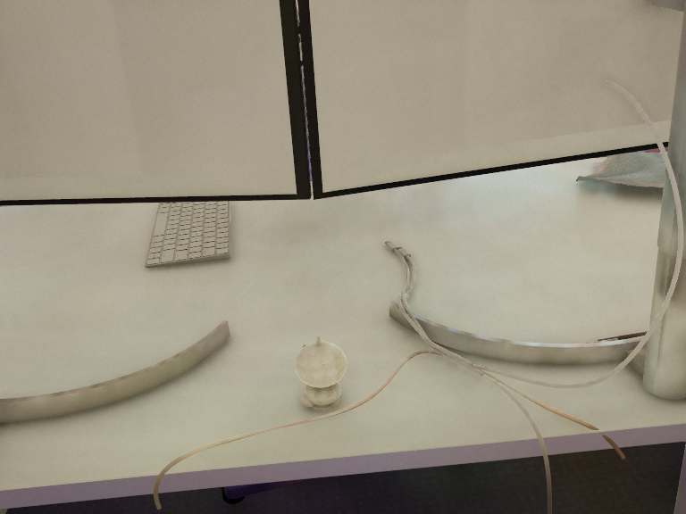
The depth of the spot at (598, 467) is 200.9 centimeters.
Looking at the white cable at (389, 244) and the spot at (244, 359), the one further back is the white cable at (389, 244).
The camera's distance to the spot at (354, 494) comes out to 196.9 centimeters.
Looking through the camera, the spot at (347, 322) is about 88.7 centimeters away.
